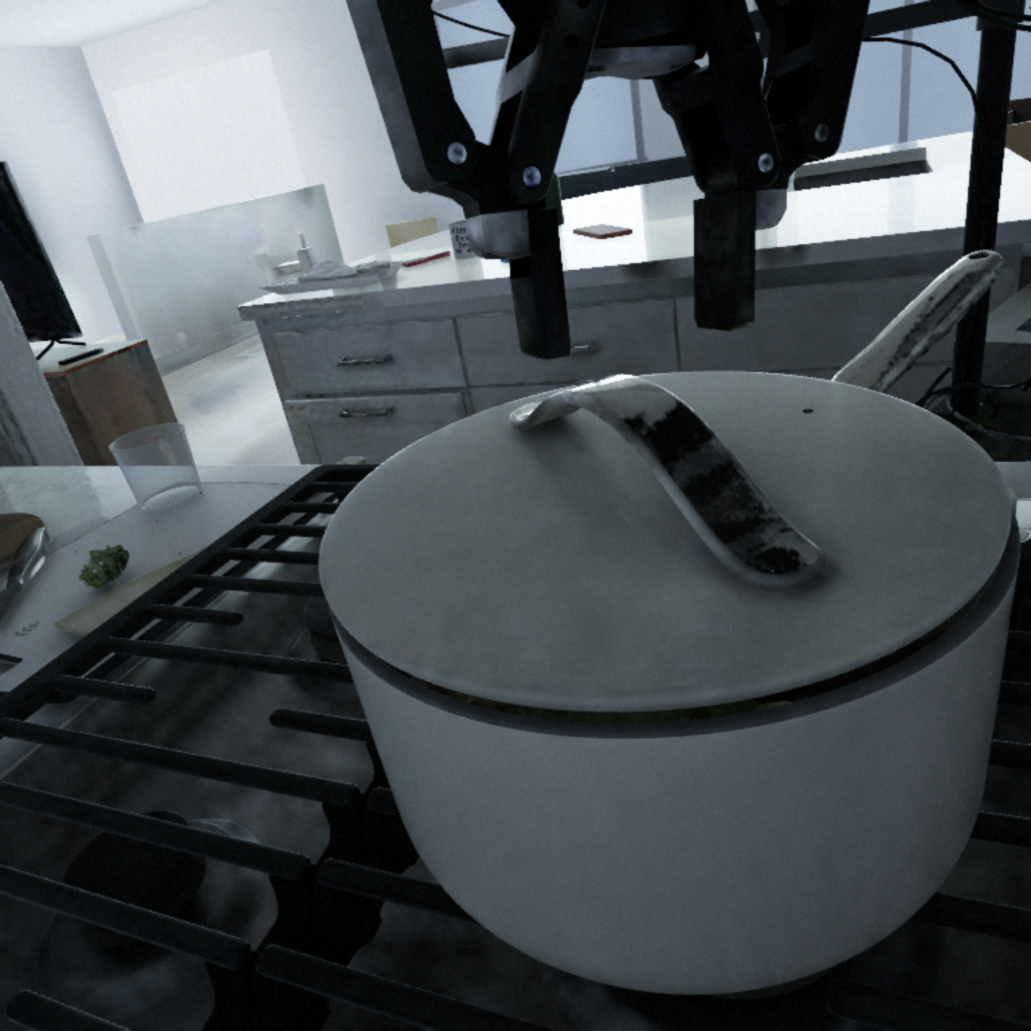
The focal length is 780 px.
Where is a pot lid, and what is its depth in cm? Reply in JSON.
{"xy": [796, 549], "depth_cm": 18.8}
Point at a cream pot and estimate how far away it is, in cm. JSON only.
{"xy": [747, 818], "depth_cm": 16.6}
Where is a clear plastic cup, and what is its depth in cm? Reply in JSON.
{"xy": [163, 474], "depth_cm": 72.3}
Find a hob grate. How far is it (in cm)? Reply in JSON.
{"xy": [340, 802], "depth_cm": 31.4}
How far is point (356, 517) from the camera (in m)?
0.26
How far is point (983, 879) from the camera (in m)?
0.30
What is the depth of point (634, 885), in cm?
17.9
